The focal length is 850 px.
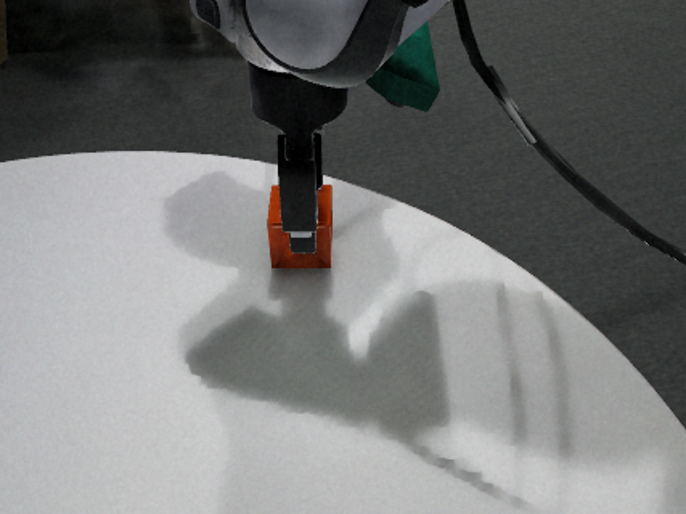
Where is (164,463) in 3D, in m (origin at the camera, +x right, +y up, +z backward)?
(-0.129, -0.149, -0.614)

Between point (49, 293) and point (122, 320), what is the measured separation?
0.077 metres

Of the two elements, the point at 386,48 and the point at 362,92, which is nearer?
the point at 386,48

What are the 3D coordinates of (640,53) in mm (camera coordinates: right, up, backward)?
(850, 581, -2406)

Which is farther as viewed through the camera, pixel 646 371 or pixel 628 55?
pixel 628 55

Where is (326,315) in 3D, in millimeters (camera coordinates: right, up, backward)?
(-14, -49, -713)

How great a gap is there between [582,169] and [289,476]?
5.242ft

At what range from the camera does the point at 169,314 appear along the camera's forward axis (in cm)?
71.6

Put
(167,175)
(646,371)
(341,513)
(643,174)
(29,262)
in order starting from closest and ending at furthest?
(341,513) → (29,262) → (167,175) → (646,371) → (643,174)

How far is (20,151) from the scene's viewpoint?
211.9 centimetres

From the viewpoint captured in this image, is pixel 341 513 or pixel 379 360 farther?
pixel 379 360

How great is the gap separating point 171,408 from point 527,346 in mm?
288

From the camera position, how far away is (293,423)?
637 millimetres

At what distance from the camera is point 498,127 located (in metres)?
2.160

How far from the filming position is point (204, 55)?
2.434 meters

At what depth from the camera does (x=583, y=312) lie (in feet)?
5.589

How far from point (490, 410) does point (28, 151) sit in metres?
1.767

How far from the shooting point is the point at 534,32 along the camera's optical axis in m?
2.498

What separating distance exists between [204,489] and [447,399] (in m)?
0.193

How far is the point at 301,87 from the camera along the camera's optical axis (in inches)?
23.85

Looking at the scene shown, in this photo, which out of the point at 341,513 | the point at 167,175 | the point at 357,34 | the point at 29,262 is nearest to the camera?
the point at 357,34

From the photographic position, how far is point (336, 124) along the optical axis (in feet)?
7.156

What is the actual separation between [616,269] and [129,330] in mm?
1325
